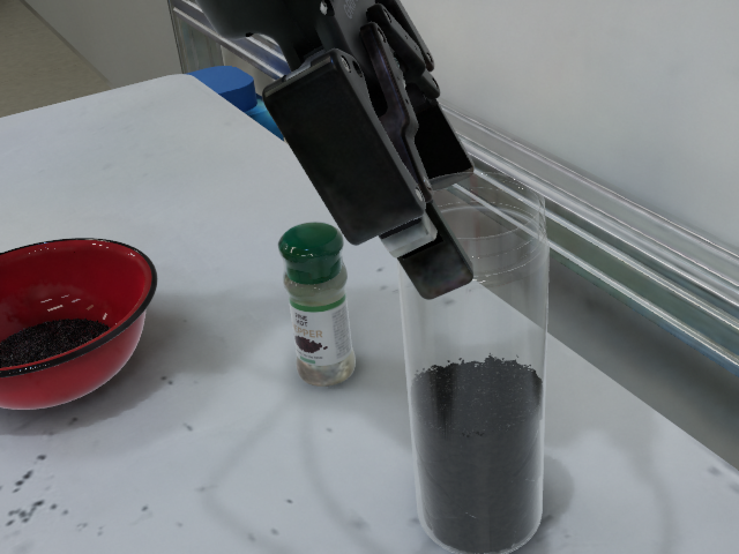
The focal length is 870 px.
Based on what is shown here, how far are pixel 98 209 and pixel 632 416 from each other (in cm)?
51.8

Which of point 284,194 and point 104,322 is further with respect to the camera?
point 284,194

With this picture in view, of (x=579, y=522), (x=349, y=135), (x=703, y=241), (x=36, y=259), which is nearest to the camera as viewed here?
(x=349, y=135)

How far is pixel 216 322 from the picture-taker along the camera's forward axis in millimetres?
625

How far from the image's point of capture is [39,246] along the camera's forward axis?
62.1 cm

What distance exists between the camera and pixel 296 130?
26.8 centimetres

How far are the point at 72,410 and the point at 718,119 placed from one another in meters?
0.52

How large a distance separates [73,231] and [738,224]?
560 millimetres

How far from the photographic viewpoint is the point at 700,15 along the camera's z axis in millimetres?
658

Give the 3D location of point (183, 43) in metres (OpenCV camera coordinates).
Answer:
(-0.350, -0.439, 1.629)

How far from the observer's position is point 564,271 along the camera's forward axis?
924 mm

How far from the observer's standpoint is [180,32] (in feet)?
5.31

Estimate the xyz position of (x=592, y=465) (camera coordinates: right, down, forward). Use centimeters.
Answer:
(12.2, 10.3, 47.5)

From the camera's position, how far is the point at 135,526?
18.34 inches

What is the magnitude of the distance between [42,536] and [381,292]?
0.930 ft

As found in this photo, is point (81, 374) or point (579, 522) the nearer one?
point (579, 522)

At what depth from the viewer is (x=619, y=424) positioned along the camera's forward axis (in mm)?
500
